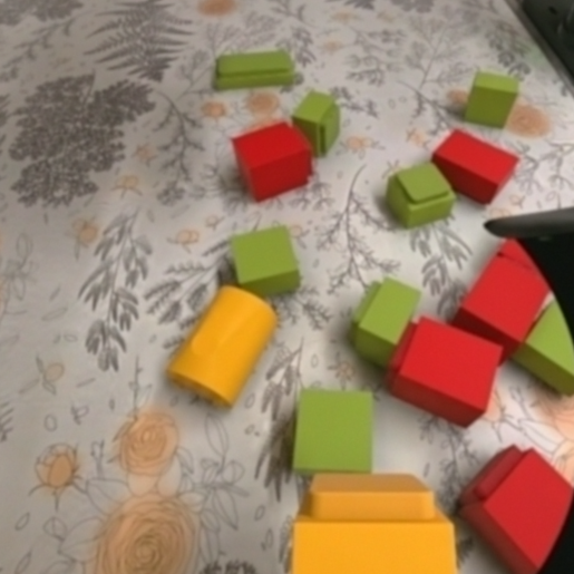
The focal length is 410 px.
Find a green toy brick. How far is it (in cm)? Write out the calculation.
Position in the image: (425, 188)
Edge pixels: (390, 204), (449, 186)
Apparent size = sqrt((449 - 390)**2 + (204 - 186)**2) = 62 px
True size ~ 3.9 cm
Distance = focal length * true size / apparent size = 410 * 3.9 / 62 = 25.8 cm
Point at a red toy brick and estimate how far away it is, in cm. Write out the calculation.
Position in the image: (428, 365)
Edge pixels: (394, 352), (491, 391)
Apparent size = sqrt((491 - 394)**2 + (391 - 352)**2) = 105 px
True size ~ 4.3 cm
Distance = focal length * true size / apparent size = 410 * 4.3 / 105 = 16.8 cm
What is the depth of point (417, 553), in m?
0.079
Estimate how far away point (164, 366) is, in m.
0.211
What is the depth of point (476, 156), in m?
0.267
